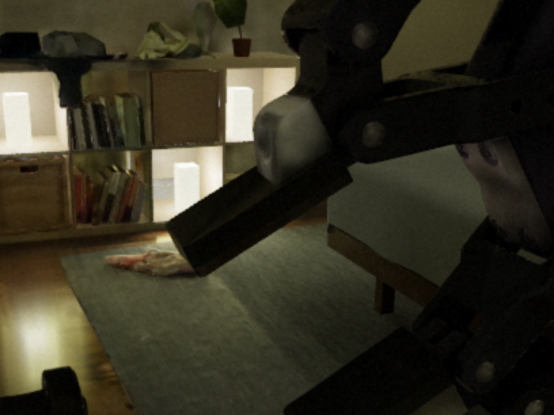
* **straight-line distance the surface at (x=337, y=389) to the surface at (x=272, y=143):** 3 inches
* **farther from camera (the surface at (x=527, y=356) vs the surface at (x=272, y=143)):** the surface at (x=527, y=356)
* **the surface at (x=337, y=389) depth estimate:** 7 inches
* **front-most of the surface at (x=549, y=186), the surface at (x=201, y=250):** the surface at (x=201, y=250)
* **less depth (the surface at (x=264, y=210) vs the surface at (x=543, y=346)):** the surface at (x=264, y=210)
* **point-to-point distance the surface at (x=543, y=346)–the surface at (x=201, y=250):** 4 inches
